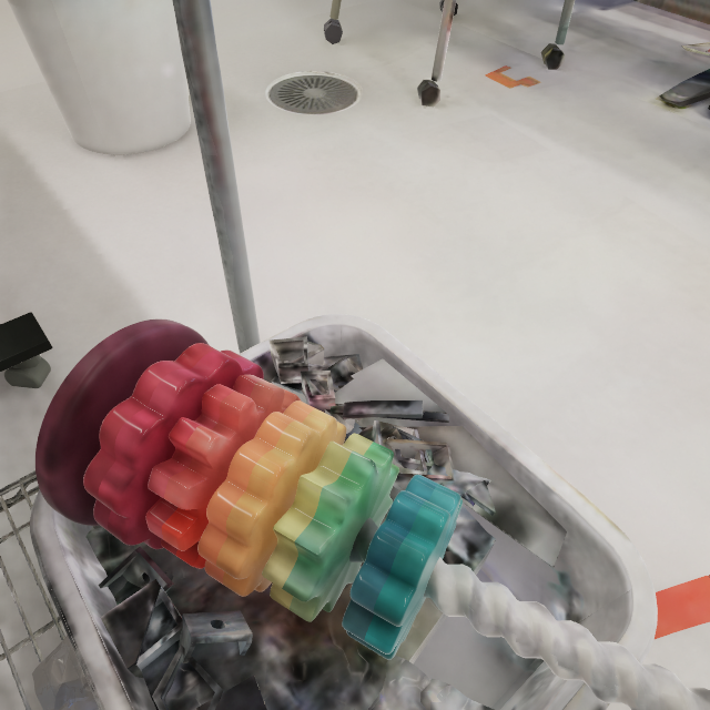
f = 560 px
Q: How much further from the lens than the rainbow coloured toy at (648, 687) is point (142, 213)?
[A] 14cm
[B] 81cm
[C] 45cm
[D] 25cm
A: B
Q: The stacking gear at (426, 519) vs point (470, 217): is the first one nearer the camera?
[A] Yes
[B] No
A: A
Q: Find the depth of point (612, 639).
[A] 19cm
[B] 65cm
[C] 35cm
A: C
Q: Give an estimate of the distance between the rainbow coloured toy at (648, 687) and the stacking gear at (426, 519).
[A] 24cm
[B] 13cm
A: B
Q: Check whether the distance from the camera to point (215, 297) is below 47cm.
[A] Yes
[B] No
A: B
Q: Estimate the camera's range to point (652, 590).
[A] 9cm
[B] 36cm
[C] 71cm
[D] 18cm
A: B
